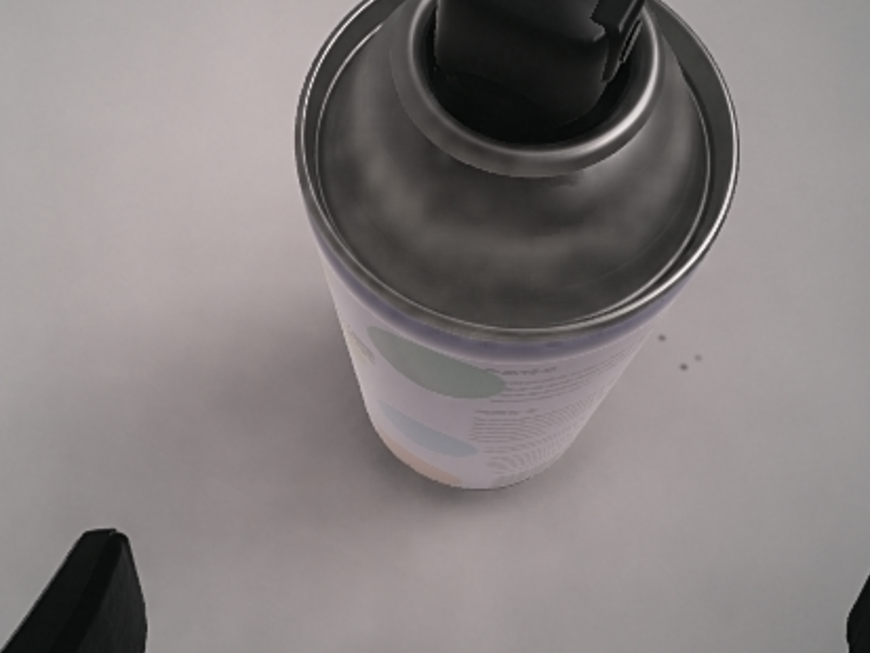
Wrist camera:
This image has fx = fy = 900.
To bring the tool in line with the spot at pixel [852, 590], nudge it right.
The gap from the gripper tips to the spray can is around 0.06 metres.
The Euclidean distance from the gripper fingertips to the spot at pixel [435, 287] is 0.04 metres.
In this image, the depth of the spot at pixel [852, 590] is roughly 0.22 metres.
